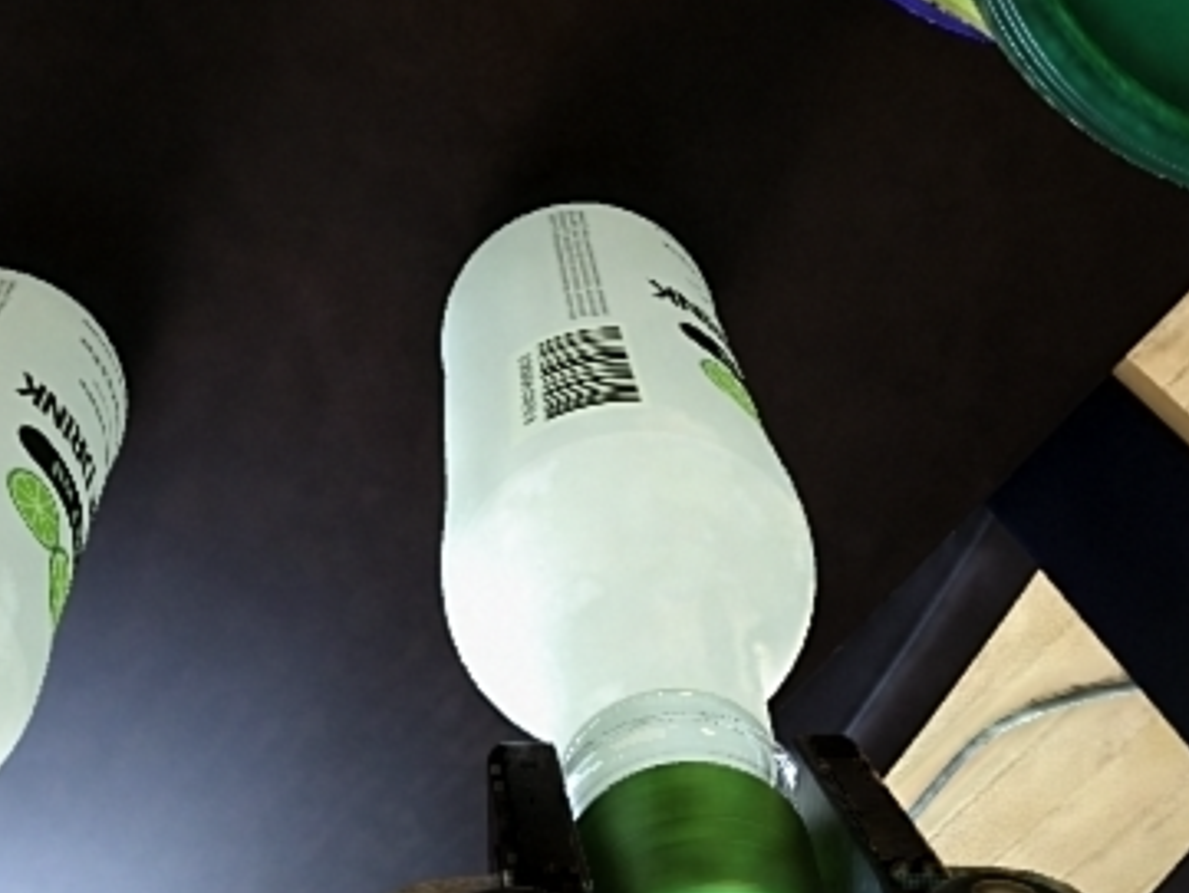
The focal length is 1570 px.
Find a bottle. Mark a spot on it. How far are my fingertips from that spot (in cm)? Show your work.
Where the fingertips would meet: pixel (668, 821), depth ≈ 17.1 cm
Bottle: pixel (640, 430), depth ≈ 19.4 cm
Forward = object depth − fingertip depth = 19.4 − 17.1 = 2.3 cm
Right of the fingertips ≈ 0.0 cm
Down from the fingertips ≈ -4.4 cm
Total distance = √(forward² + right² + down²) = √(2.3² + 0.0² + (-4.4)²) = 5.0 cm
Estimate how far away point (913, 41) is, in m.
0.266
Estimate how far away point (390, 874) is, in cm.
35.8
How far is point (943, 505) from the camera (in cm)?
31.1
